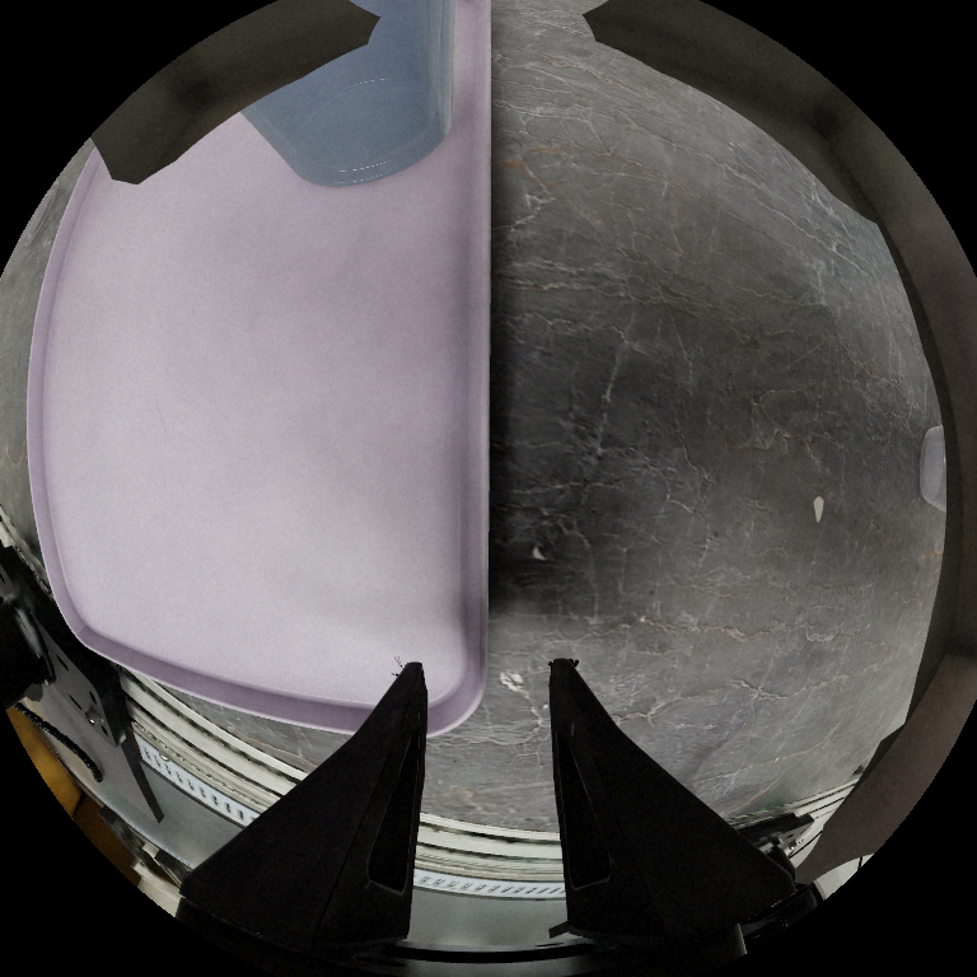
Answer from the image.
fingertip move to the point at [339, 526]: 4.6 cm left, 3.1 cm up, 3.5 cm forward
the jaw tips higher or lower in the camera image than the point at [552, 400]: lower
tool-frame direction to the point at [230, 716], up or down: down
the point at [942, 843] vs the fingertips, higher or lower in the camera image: lower
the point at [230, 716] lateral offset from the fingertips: 13.1 cm left
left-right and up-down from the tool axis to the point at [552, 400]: 2.2 cm right, 6.7 cm up
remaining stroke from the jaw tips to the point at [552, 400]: 5.0 cm
